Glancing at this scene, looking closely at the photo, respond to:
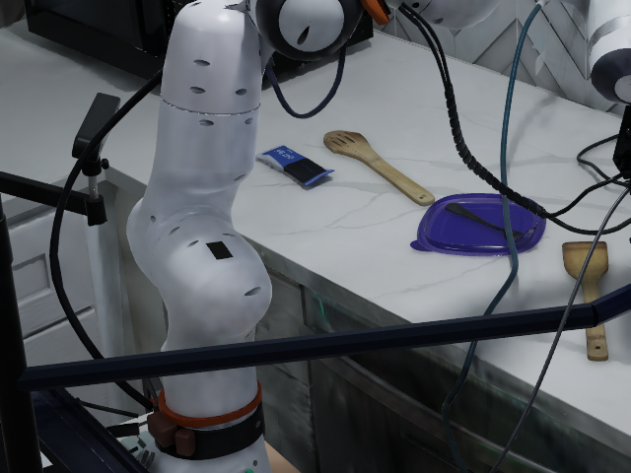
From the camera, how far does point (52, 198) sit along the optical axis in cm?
233.2

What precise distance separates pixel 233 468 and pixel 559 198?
706 mm

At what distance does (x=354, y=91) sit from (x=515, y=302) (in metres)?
0.747

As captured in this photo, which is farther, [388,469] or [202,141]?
[388,469]

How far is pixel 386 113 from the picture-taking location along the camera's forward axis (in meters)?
2.856

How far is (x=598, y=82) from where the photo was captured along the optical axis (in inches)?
79.35

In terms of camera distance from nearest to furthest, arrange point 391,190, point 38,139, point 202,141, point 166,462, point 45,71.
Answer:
point 202,141 → point 166,462 → point 391,190 → point 38,139 → point 45,71

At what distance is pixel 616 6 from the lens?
2028mm

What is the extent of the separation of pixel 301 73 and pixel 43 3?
49.5 cm

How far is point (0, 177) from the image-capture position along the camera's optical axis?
237.9 centimetres

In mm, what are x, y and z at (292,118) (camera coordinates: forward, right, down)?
(2867, -37, -187)

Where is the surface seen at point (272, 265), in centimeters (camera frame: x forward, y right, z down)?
(248.9, -5.9, 4.0)

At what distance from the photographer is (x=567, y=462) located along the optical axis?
7.049 ft

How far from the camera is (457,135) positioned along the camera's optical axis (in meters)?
2.000

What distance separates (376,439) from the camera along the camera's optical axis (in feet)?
8.082

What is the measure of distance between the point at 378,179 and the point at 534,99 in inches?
14.25

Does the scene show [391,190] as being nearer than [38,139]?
Yes
